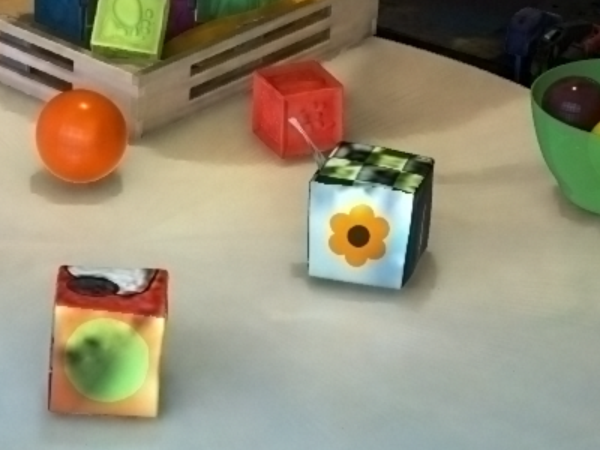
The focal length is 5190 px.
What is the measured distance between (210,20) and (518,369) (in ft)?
2.030

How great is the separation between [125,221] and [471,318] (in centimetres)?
29.2

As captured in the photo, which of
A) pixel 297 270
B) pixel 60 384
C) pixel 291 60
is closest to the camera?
pixel 60 384

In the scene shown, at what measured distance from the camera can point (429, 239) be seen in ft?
12.960

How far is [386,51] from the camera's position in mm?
4258

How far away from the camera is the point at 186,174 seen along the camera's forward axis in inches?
158.57

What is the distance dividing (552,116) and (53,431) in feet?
1.844

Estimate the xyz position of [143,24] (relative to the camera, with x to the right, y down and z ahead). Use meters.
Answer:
(-0.123, -0.157, 4.076)

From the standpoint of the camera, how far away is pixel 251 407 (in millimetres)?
3692

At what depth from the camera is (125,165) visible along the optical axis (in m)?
4.036

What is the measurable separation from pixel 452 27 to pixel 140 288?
80.1cm

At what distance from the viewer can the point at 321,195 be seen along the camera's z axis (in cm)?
384.8

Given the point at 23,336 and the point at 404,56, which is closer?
the point at 23,336

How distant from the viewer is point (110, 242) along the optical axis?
3.915 metres

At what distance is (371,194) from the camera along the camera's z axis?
3842 millimetres

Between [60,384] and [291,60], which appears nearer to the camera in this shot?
[60,384]

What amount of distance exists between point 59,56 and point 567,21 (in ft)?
1.527

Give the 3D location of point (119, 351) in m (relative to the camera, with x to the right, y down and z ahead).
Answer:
(-0.127, 0.089, 3.641)

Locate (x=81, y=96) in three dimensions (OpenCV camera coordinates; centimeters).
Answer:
(-16.7, -9.8, 397.4)

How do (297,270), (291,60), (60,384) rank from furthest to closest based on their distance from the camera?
(291,60) → (297,270) → (60,384)

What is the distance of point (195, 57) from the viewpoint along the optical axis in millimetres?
4104

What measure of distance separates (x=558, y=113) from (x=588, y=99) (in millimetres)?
25
